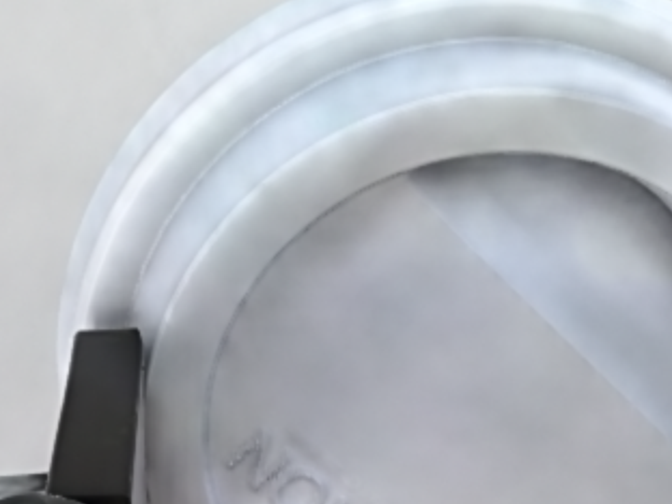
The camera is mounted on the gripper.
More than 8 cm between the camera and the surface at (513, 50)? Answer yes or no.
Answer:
Yes
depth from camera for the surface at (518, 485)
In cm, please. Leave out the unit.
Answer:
16
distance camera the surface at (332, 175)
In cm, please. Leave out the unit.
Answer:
14
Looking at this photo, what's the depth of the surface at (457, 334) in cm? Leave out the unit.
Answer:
15
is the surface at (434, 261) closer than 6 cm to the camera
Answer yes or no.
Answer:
No
